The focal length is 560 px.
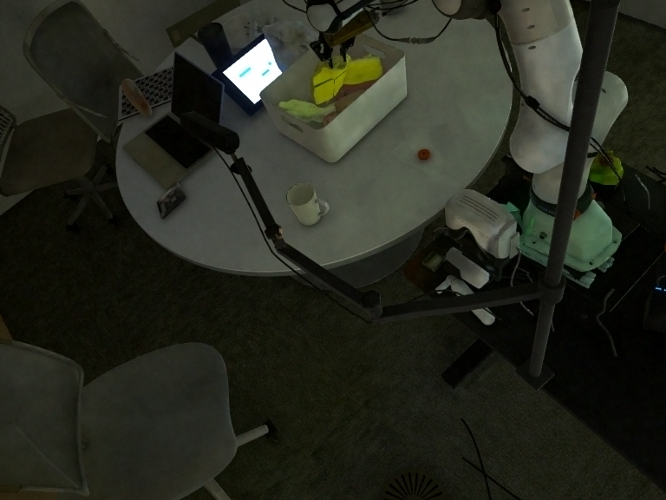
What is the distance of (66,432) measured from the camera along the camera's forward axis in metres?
1.600

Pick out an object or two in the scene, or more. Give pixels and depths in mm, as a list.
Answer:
- yellow cloth (341,73): 1620 mm
- chair (77,38): 2324 mm
- open laptop (168,158): 1872 mm

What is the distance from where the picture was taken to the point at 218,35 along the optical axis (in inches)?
73.15

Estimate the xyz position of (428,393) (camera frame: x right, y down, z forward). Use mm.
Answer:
(343, 513, 1986)

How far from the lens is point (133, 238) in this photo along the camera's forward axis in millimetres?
2730

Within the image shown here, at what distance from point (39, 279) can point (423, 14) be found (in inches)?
84.70

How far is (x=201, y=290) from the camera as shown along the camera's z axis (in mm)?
2464

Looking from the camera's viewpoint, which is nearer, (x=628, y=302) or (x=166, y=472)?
(x=628, y=302)

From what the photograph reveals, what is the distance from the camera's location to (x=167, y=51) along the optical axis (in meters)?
3.207

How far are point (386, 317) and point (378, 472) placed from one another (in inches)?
45.66

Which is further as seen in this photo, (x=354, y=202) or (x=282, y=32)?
(x=282, y=32)

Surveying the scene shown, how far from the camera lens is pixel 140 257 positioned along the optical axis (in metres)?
2.651

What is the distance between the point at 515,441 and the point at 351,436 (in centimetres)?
55.4

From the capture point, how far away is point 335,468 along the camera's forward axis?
1.921 meters

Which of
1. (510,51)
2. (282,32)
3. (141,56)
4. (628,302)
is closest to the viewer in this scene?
(628,302)

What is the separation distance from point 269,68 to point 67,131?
117.3 cm

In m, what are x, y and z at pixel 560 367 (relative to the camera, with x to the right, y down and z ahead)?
(0.493, 0.255, 1.203)

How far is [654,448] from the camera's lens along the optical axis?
3.545 feet
